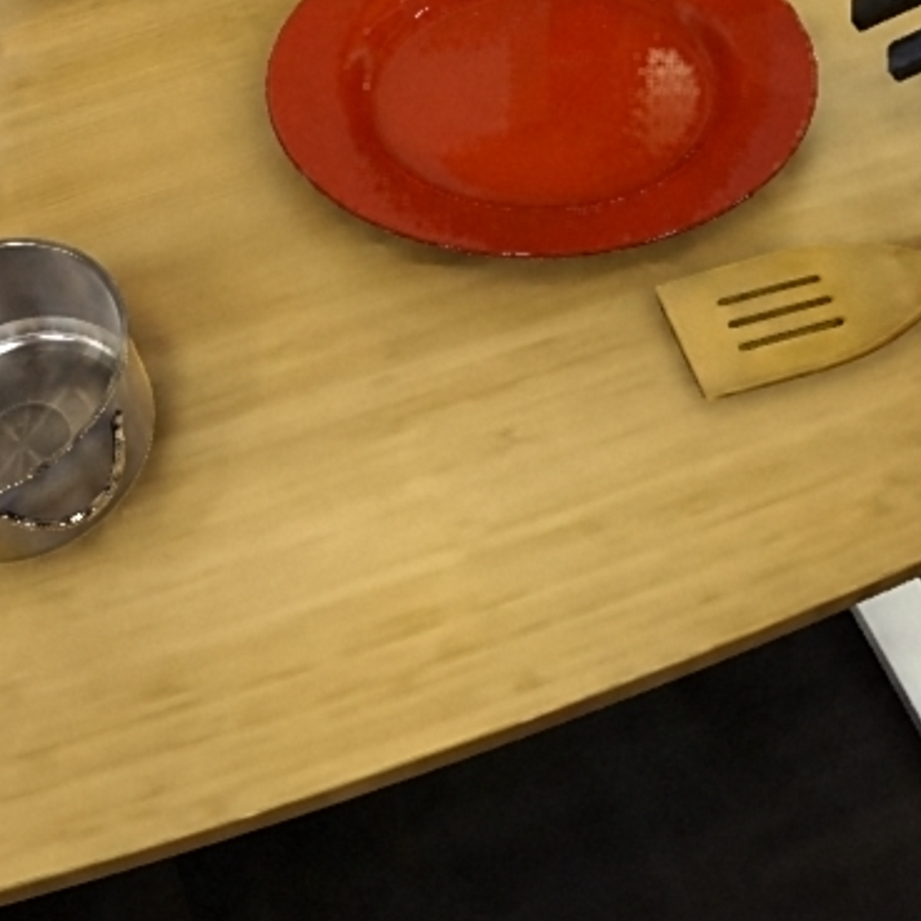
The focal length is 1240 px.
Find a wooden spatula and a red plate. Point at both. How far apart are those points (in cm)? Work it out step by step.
Wooden spatula: pixel (864, 299), depth ≈ 49.4 cm
Red plate: pixel (709, 91), depth ≈ 58.2 cm
Difference in the image plane ≈ 11.6 cm
Depth difference = 58.2 − 49.4 = 8.8 cm
Straight-line distance = √(difference in the image plane² + depth difference²) = √(11.6² + 8.8²) = 14.6 cm
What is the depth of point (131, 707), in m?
0.395
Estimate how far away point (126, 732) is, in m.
0.389
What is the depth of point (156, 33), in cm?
61.5
